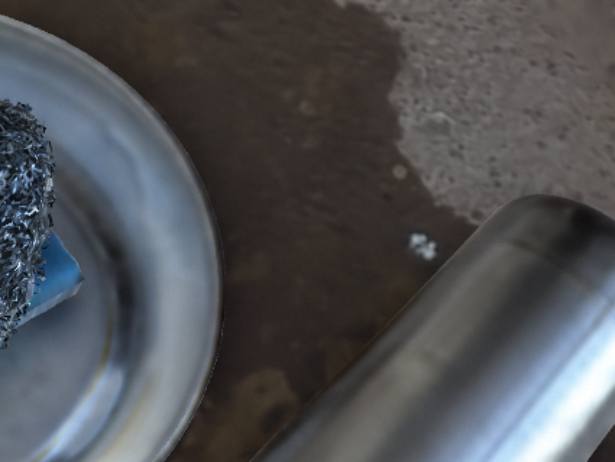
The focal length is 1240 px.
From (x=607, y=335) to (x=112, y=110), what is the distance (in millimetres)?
162

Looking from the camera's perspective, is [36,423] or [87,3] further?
[87,3]

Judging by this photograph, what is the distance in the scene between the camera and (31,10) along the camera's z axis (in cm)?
41.3

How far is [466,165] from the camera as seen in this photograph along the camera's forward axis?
0.41m

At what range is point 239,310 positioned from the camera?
378 mm

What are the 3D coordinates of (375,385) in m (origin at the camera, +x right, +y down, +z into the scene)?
(0.017, 0.039, 0.307)

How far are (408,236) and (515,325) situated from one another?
0.293 feet

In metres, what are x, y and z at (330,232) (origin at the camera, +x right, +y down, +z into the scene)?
(0.007, 0.000, 0.395)

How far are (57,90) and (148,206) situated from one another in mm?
46

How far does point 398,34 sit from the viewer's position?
435 millimetres

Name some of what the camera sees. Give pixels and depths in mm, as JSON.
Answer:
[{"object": "steel water bottle", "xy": [417, 458], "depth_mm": 291}]

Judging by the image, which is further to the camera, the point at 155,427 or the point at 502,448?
the point at 155,427

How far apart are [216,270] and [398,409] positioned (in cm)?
7.9

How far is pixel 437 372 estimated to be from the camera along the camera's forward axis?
30.6 centimetres

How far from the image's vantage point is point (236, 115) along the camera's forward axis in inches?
16.08

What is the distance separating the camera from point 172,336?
0.35 metres

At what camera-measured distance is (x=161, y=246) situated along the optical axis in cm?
37.0

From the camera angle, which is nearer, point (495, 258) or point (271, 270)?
point (495, 258)
